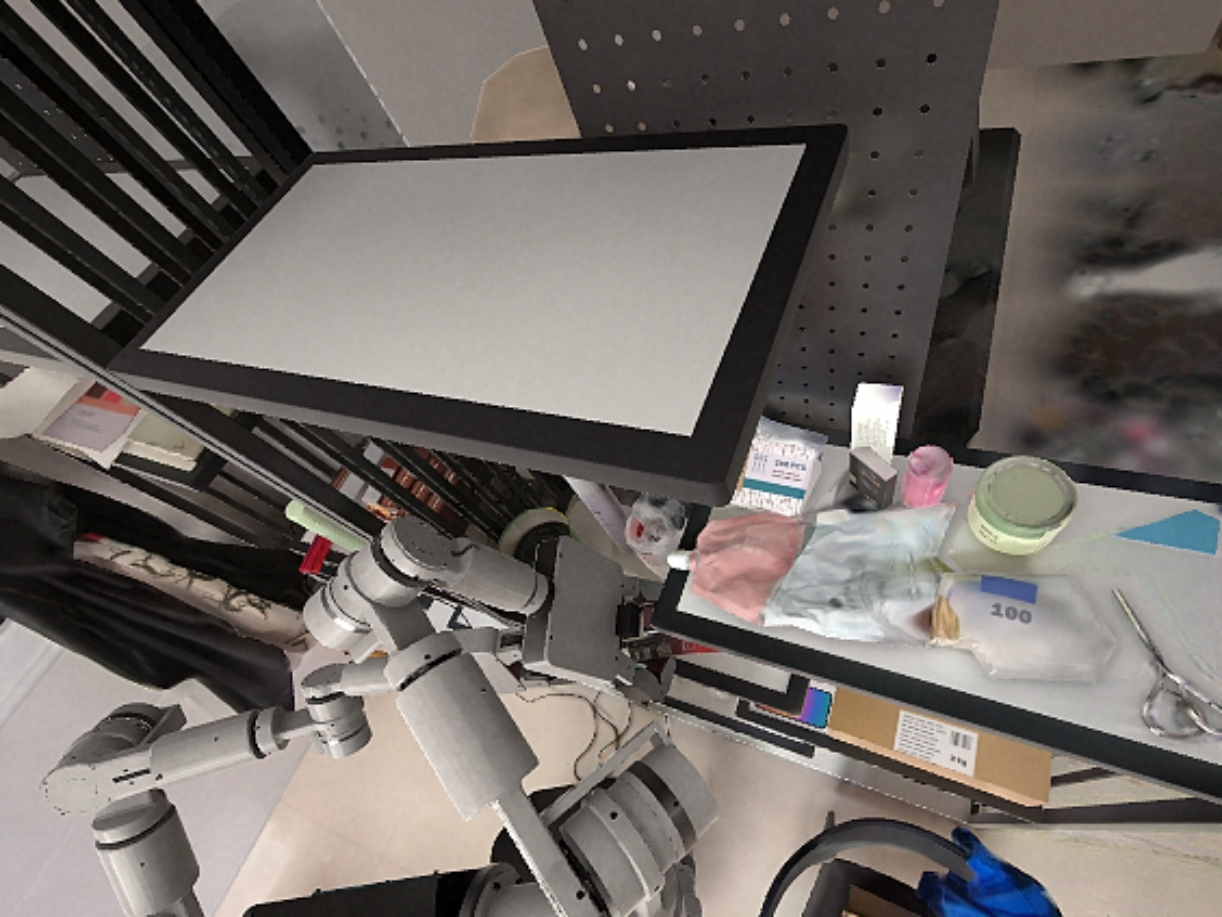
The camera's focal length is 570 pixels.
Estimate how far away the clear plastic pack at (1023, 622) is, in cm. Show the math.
True size ~ 9.5 cm
Endpoints: (1021, 678), (1025, 574)
Size in pixels = sqrt((1025 - 1021)**2 + (678 - 574)**2) = 104 px
Distance = focal length * true size / size in pixels = 570 * 9.5 / 104 = 52.1 cm
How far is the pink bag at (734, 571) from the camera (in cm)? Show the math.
True size ~ 12.3 cm
Endpoints: (718, 606), (763, 511)
Size in pixels = sqrt((763 - 718)**2 + (606 - 511)**2) = 105 px
Distance = focal length * true size / size in pixels = 570 * 12.3 / 105 = 66.8 cm
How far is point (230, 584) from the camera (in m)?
1.36
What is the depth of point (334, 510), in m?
0.69
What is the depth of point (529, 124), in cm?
61.6
